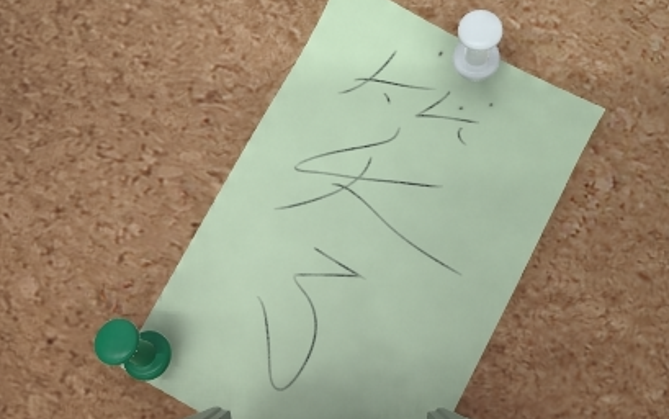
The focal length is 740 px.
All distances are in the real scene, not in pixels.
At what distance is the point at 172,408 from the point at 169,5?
70 mm

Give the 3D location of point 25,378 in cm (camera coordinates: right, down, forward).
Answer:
(-5.0, 2.8, 12.1)

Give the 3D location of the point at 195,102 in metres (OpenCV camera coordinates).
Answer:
(-0.024, -0.019, 0.129)

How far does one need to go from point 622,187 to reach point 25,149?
103 millimetres

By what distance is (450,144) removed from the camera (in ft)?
0.414

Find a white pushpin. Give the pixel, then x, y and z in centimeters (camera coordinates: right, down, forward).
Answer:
(483, 48), at (2.3, -2.5, 11.5)

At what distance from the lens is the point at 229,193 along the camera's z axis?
124mm

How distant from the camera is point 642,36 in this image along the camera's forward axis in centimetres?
13.0

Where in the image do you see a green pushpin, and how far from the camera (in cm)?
[148, 357], 11.5 cm

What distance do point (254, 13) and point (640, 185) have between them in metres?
0.074

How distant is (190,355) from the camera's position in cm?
12.1

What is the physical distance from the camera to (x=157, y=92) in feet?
0.425

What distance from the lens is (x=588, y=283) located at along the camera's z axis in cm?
12.2

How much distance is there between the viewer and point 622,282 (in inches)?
4.82

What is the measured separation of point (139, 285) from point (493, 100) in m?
0.068

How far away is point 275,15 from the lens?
0.433 ft
